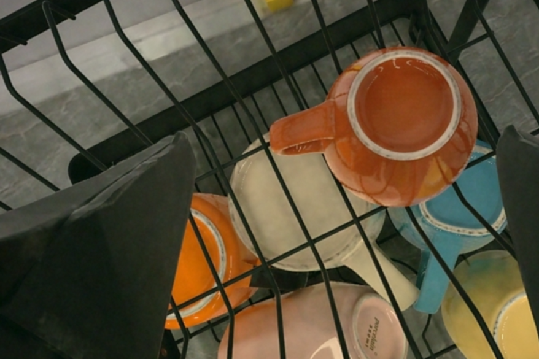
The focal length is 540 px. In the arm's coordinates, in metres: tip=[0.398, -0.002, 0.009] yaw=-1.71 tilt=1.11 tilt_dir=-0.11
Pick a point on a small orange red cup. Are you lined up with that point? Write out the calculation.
Small orange red cup: pixel (403, 99)
Where the gripper would land if lowered straight down: (350, 149)
Error right in the image: about 0.019 m
Error up in the image: about 0.017 m
Image right, in the arm's axes = (cos(yaw), sin(yaw)) = (cos(-1.71), sin(-1.71)) = (-0.139, -0.990)
Image up, in the arm's axes = (-sin(yaw), cos(yaw)) = (0.990, -0.139)
Move = error right * image right + error up * image up = 0.019 * (-0.139, -0.990) + 0.017 * (0.990, -0.139) = (0.014, -0.021) m
New position = tip + move = (0.398, -0.002) + (0.014, -0.021) = (0.412, -0.023) m
Distance to move = sqrt(0.014^2 + (-0.021)^2) = 0.025 m
Lined up (within 0.02 m)? 0.025 >= 0.02, so no
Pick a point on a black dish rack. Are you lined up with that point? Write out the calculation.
Black dish rack: pixel (51, 5)
Where the gripper would land if lowered straight down: (350, 149)
Error right in the image: about -0.110 m
Error up in the image: about 0.055 m
Image right, in the arm's axes = (cos(yaw), sin(yaw)) = (cos(-1.71), sin(-1.71)) = (-0.139, -0.990)
Image up, in the arm's axes = (-sin(yaw), cos(yaw)) = (0.990, -0.139)
Move = error right * image right + error up * image up = -0.110 * (-0.139, -0.990) + 0.055 * (0.990, -0.139) = (0.070, 0.101) m
New position = tip + move = (0.398, -0.002) + (0.070, 0.101) = (0.468, 0.099) m
Distance to move = sqrt(0.070^2 + 0.101^2) = 0.123 m
Lined up (within 0.02 m)? 0.123 >= 0.02, so no
